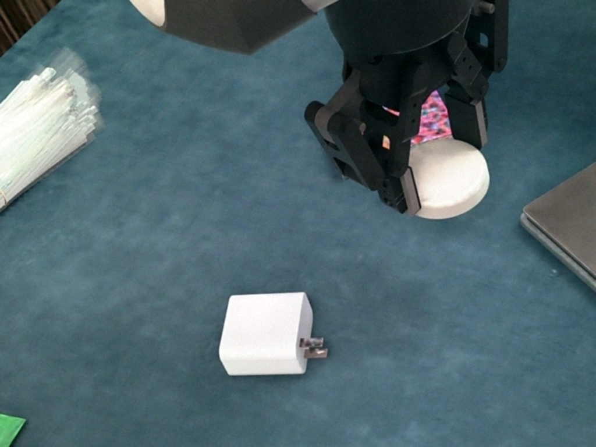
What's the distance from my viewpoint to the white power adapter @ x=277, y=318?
~643 mm
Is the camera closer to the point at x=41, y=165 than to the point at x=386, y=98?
no
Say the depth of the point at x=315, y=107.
~498 mm
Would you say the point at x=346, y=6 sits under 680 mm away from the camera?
yes
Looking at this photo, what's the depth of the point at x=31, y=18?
~1367 mm
